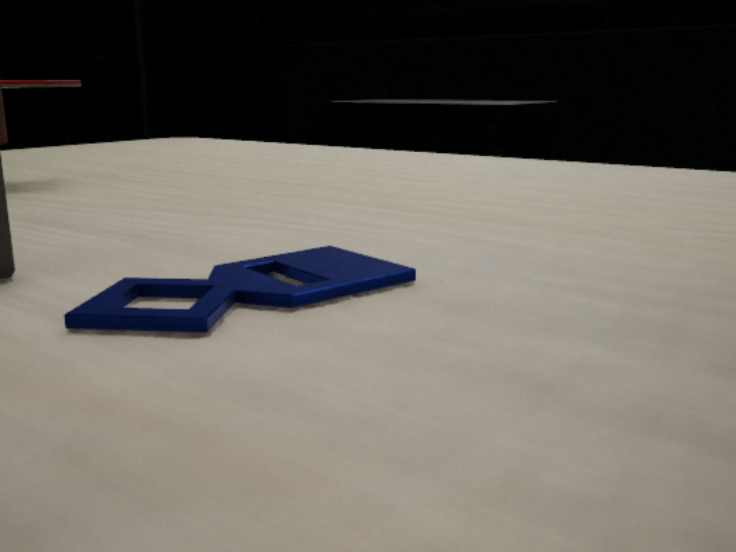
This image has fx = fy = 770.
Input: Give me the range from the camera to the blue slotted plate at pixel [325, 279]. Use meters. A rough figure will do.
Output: Approx. 0.17 m
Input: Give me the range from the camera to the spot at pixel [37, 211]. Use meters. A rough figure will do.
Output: Approx. 0.28 m
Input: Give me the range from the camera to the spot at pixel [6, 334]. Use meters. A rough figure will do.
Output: Approx. 0.14 m
